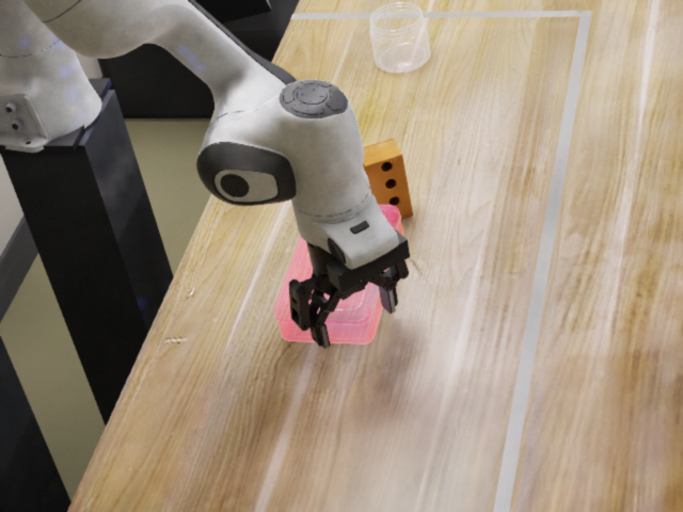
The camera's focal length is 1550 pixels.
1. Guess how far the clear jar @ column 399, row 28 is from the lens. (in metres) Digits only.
2.31
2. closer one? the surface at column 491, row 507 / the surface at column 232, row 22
surface at column 491, row 507
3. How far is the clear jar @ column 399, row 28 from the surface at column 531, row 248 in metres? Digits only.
0.53
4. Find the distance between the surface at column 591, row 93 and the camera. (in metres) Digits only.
2.15
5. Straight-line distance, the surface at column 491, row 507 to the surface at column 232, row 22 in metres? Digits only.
2.22
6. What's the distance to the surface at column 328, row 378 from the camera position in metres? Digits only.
1.81
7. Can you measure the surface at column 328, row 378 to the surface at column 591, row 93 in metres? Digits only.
0.62
